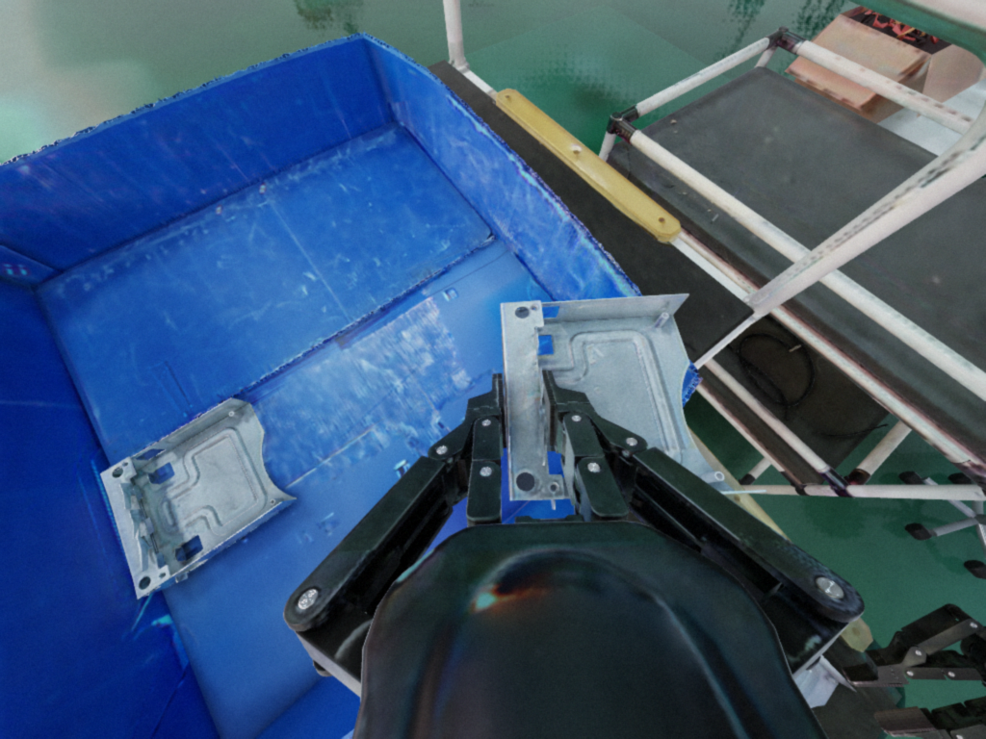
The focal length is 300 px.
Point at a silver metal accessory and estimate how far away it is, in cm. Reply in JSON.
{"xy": [236, 500], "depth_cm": 26.5}
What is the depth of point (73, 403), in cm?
27.9
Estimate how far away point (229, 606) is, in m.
0.246
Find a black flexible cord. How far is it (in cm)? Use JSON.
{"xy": [738, 352], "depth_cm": 96.4}
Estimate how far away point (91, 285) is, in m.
0.316
